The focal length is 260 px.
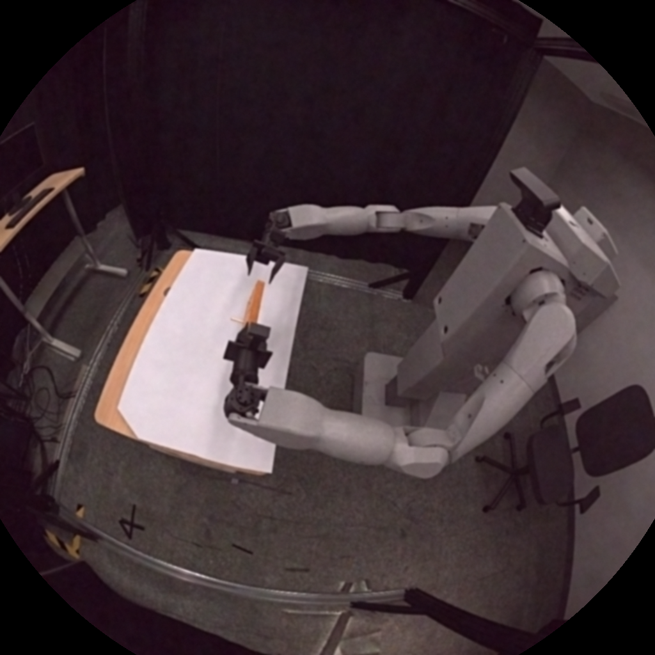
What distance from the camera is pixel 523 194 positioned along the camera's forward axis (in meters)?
0.429

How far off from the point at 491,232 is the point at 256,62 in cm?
165.7

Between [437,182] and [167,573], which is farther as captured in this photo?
[437,182]

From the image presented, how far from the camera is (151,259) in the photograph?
180.8 cm

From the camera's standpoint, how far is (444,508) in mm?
1214

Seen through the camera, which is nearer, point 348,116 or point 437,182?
point 348,116

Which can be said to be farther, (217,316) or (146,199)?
(146,199)

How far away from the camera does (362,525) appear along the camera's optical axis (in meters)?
1.118

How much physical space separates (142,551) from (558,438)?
2.496 meters

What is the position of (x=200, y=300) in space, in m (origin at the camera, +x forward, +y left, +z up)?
(0.863, 0.458, 0.098)

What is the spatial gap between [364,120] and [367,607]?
2759mm

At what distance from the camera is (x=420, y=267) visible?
1.818 m

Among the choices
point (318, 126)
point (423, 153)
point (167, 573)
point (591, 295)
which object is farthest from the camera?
point (423, 153)

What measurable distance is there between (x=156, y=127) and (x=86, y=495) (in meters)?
2.557

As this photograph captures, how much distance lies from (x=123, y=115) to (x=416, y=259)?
108.54 inches

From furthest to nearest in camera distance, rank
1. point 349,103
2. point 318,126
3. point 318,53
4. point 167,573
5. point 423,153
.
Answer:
point 423,153 > point 318,126 > point 349,103 > point 318,53 > point 167,573

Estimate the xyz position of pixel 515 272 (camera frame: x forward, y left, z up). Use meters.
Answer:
(0.485, -0.432, 0.127)

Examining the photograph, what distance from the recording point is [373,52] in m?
0.902

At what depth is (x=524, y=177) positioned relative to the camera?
0.401m

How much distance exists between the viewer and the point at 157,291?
34.38 inches

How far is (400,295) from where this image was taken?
2.083 metres

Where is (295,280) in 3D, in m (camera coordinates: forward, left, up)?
(1.003, 0.123, 0.183)

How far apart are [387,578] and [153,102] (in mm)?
3464
